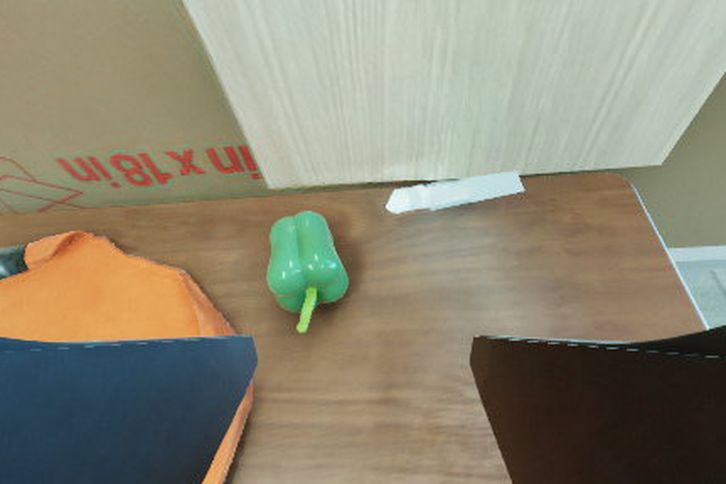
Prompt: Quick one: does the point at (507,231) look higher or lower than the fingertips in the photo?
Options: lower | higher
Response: higher

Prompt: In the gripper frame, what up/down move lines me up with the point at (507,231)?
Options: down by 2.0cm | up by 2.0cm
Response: down by 2.0cm

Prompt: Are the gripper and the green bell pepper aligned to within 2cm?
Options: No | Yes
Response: No

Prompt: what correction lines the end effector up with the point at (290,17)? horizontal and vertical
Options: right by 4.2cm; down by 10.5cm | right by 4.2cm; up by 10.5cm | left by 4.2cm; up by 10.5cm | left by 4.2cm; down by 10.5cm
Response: left by 4.2cm; up by 10.5cm

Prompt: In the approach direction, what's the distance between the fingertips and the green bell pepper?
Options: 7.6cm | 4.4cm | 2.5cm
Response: 7.6cm

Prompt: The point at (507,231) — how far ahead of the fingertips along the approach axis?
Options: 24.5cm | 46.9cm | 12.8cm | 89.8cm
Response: 12.8cm

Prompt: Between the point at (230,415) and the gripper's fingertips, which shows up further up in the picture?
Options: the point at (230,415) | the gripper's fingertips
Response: the gripper's fingertips

